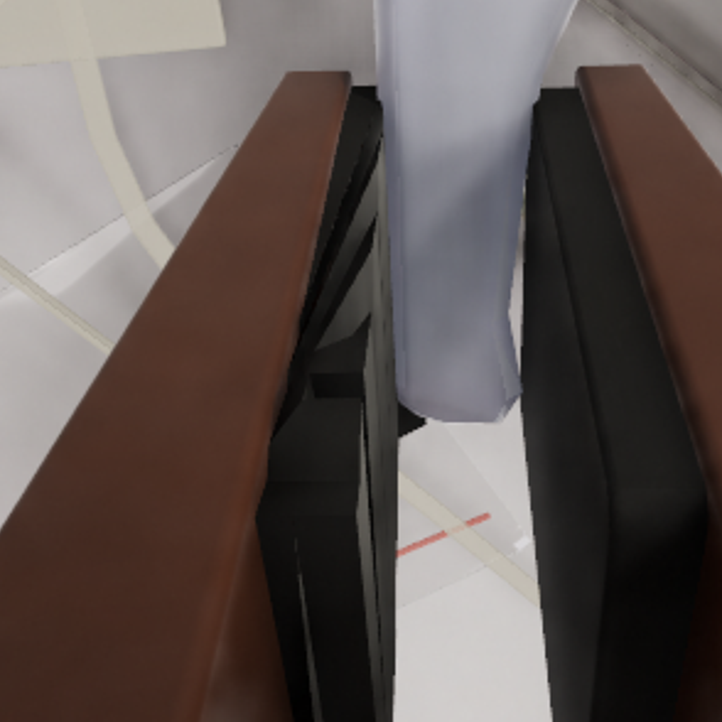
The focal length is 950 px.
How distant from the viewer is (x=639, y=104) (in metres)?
0.05

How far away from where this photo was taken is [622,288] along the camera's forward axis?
0.04 meters

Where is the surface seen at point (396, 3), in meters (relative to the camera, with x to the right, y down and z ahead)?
(0.002, -0.020, 0.051)

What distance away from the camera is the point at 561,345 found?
1.66 inches

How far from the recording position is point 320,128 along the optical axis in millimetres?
51

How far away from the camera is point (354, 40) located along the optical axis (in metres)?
0.08

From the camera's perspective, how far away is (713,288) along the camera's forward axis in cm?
3.6

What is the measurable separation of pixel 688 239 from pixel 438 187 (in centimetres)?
2.1

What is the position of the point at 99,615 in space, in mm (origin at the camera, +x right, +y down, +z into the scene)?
(-7, 7, 26)

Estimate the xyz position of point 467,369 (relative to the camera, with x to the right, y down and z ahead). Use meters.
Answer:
(0.007, 0.000, 0.065)

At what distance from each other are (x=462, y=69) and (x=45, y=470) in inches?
1.31

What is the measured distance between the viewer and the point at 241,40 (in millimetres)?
84

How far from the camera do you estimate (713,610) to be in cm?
2.9

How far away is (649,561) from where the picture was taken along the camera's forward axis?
3.0 centimetres
